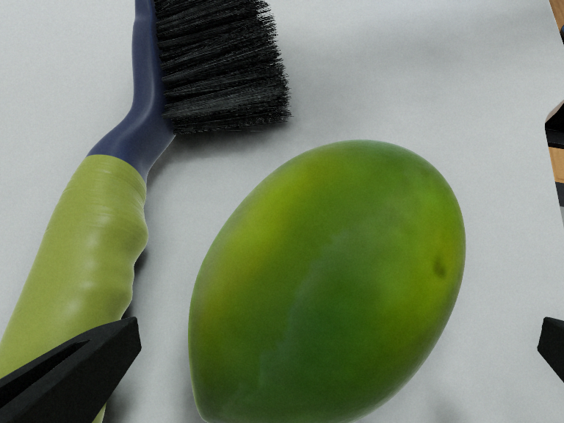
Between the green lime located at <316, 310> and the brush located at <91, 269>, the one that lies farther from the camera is the brush.
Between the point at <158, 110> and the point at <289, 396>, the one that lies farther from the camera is the point at <158, 110>.
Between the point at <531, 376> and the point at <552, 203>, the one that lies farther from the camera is the point at <552, 203>.
